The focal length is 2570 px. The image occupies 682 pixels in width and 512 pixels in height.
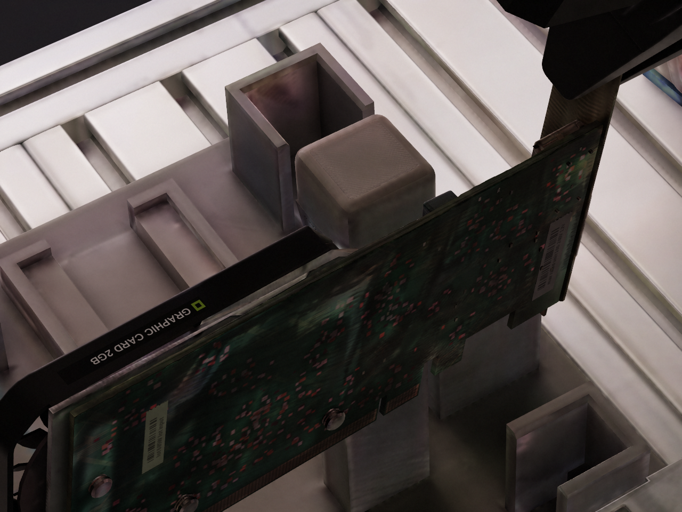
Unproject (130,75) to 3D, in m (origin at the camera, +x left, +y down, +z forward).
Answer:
(0.075, -0.064, 0.911)

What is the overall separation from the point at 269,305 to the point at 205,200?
12.76 inches

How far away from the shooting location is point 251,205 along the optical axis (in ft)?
2.808

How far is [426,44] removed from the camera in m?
0.917

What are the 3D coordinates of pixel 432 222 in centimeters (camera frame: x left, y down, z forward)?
(-2.0, -0.7, 55.9)

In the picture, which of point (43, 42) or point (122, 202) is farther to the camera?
point (43, 42)

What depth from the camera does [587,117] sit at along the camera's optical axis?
587 mm

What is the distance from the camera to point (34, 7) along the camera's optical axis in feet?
7.087

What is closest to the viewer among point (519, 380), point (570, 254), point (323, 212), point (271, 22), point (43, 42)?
point (570, 254)

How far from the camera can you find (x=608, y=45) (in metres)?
0.551

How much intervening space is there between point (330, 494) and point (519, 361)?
74 mm

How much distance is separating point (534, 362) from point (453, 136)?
0.114 meters

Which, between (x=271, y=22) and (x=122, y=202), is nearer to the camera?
(x=122, y=202)

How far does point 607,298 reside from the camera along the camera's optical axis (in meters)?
0.834

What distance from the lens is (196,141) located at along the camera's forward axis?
88.8 centimetres

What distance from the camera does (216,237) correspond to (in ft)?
2.720

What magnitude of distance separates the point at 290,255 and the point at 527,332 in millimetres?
251
